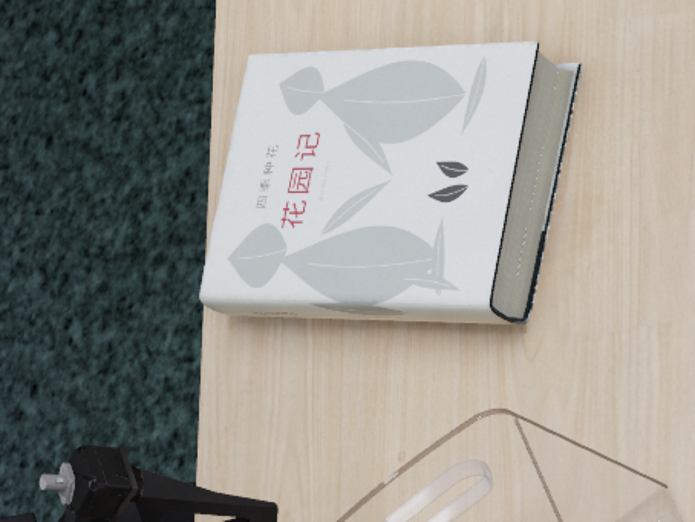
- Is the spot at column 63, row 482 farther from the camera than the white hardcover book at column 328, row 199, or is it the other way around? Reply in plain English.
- Of the two, the spot at column 63, row 482 and the white hardcover book at column 328, row 199, the farther is the white hardcover book at column 328, row 199.
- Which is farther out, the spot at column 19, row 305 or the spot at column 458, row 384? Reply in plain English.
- Of the spot at column 19, row 305 and the spot at column 458, row 384, the one farther from the camera is the spot at column 19, row 305.
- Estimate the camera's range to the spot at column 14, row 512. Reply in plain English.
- The distance between the lens and the spot at column 14, row 512 is 9.5 feet.
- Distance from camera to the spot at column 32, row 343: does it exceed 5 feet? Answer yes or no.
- Yes
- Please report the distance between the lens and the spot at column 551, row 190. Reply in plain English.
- In camera coordinates, the spot at column 551, row 190 has a depth of 5.7 feet.
